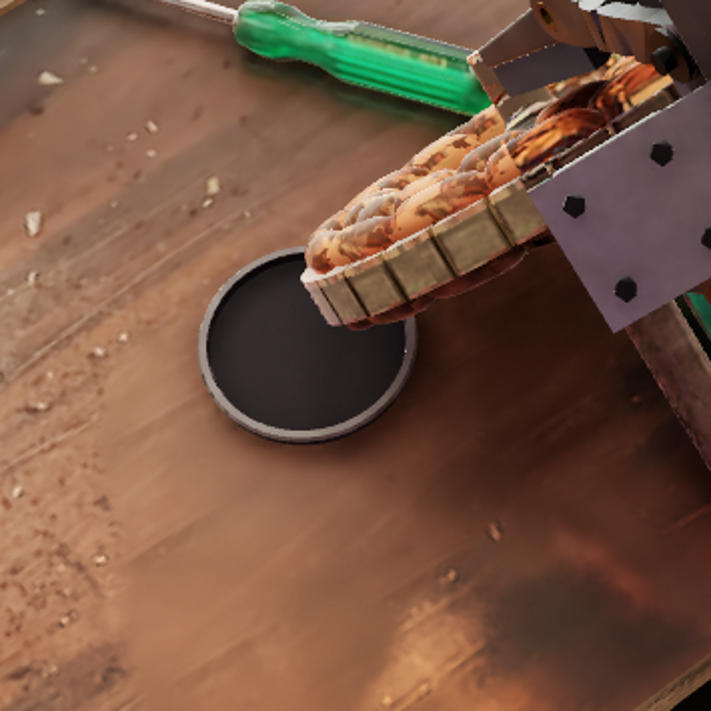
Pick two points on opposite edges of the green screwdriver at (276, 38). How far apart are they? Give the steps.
Real size ≈ 1.5 cm
Edge pixels: (271, 59), (285, 4)
Size in pixels = √((285 − 271)² + (59 − 4)²) = 57 px
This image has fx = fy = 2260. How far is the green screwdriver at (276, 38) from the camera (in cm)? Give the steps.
Depth = focal length × real size ÷ size in pixels = 2260 × 1.5 ÷ 57 = 59.5 cm
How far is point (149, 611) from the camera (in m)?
0.547
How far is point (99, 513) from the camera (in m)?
0.560
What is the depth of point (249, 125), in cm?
60.6
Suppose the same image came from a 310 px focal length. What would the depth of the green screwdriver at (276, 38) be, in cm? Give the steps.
Depth = focal length × real size ÷ size in pixels = 310 × 1.5 ÷ 57 = 8.2 cm
